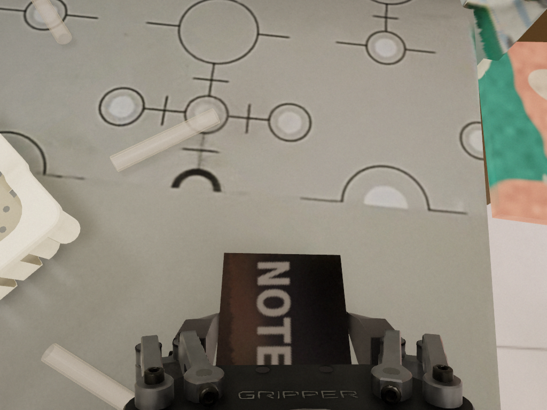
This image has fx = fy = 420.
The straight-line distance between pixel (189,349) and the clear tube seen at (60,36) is 33.2 cm.
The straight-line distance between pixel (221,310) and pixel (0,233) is 20.0 cm.
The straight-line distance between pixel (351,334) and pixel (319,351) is 1.8 cm.
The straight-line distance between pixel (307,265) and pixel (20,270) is 19.1 cm.
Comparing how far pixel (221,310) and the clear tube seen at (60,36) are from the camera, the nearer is pixel (221,310).
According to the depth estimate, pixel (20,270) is 27.8 cm from the camera.
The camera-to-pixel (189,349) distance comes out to 13.4 cm.
